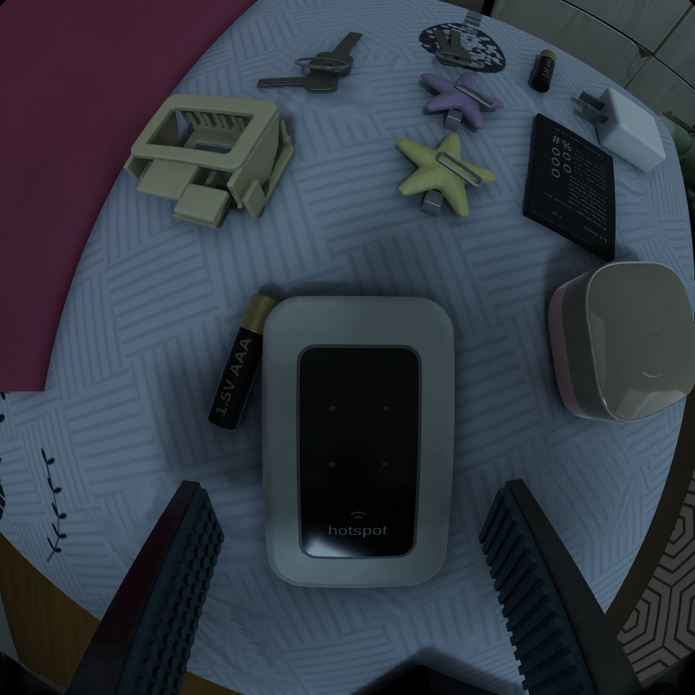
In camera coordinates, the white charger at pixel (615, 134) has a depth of 10.7 centimetres.
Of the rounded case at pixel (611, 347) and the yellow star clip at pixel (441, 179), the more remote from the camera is the yellow star clip.
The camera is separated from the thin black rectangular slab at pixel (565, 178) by 11.1 centimetres.
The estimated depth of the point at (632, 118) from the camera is 10.1 centimetres.
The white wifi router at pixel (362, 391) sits 9.3 centimetres from the camera.
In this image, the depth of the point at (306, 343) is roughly 9.4 centimetres.
